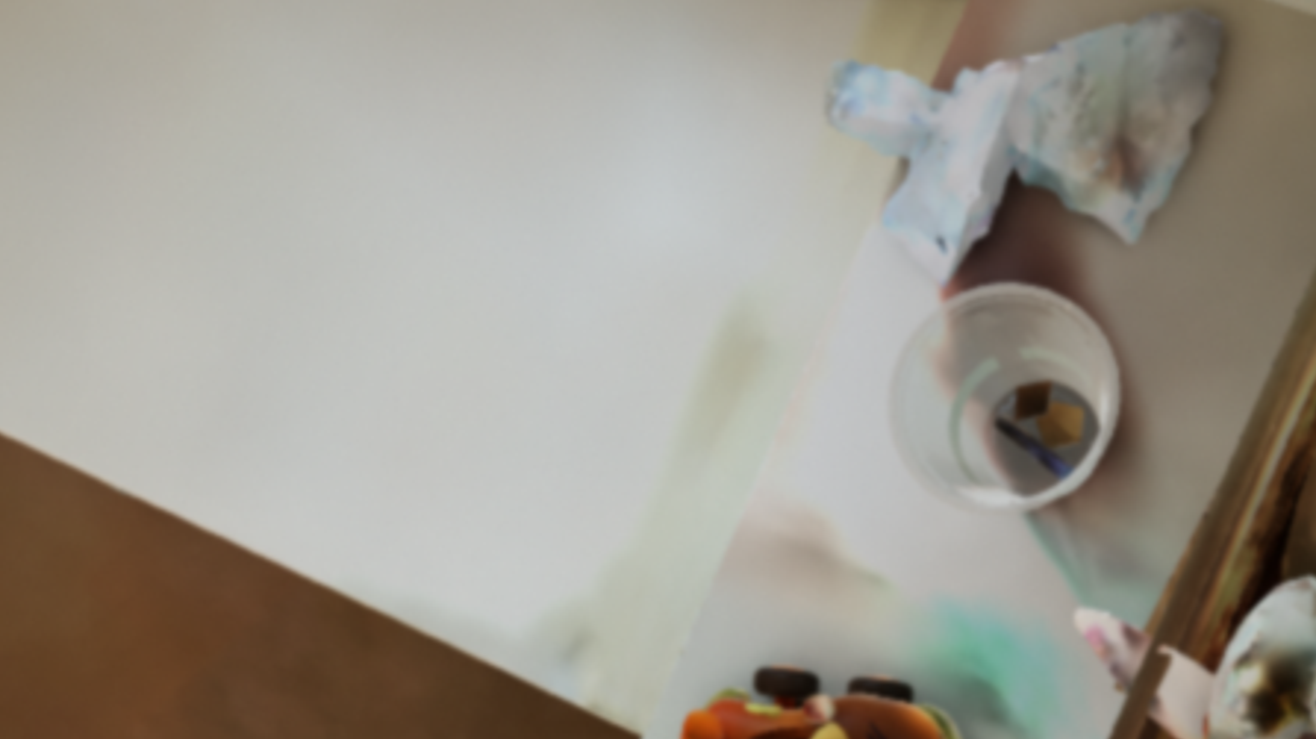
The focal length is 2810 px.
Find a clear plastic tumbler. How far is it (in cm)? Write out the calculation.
Position in the image: (943, 437)
Edge pixels: (1003, 283), (1003, 514)
Apparent span = 514 - 283 = 231 px
True span ≈ 9.3 cm
Depth = focal length * true span / apparent span = 2810 * 9.3 / 231 = 113.1 cm
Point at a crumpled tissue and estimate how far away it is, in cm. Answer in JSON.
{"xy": [1111, 166], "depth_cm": 121.4}
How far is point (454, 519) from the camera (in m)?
1.55
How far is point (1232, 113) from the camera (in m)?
1.22
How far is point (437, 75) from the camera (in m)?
1.58
